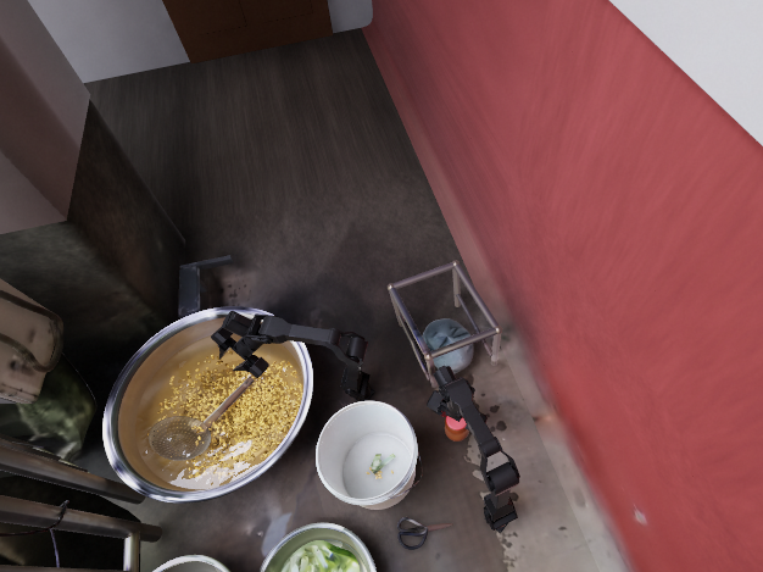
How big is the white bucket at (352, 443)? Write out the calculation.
Actual size ~ 33.9 cm
Opposite edges: (355, 402), (378, 509)
Size in the image = sqrt((378 - 355)**2 + (509 - 402)**2) = 109 px
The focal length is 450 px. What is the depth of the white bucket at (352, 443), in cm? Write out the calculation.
Depth = focal length * actual size / size in the image = 450 * 33.9 / 109 = 140.0 cm
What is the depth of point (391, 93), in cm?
257.5
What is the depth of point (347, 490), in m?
1.470
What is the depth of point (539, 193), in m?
1.300
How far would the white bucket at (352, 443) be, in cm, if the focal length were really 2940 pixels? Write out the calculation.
Depth = focal length * actual size / size in the image = 2940 * 33.9 / 109 = 914.4 cm
